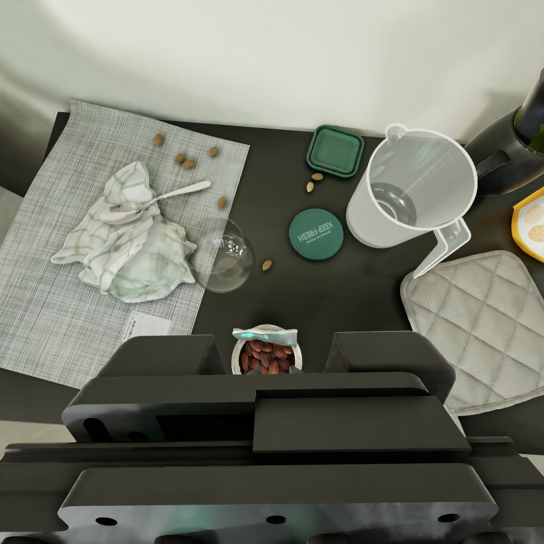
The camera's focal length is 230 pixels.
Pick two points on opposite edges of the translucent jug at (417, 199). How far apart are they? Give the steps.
Real size ≈ 12.9 cm
Endpoints: (363, 173), (466, 224)
Size in the image = √((466 - 363)² + (224 - 173)²) = 115 px
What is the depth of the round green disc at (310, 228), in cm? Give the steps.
Real size ≈ 8.8 cm
Endpoints: (297, 215), (335, 253)
Size in the image = √((335 - 297)² + (253 - 215)²) = 54 px
Distance from the camera = focal length × real size / size in the image = 230 × 8.8 / 54 = 37.5 cm
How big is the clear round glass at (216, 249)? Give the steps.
Real size ≈ 10.2 cm
Endpoints: (201, 218), (236, 289)
Size in the image = √((236 - 201)² + (289 - 218)²) = 79 px
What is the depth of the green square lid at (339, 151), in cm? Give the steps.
Real size ≈ 9.0 cm
Endpoints: (310, 143), (360, 158)
Size in the image = √((360 - 310)² + (158 - 143)²) = 52 px
Distance from the camera = focal length × real size / size in the image = 230 × 9.0 / 52 = 39.8 cm
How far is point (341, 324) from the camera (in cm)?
35.3
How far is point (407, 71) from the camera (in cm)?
32.3
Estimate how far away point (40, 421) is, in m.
0.316
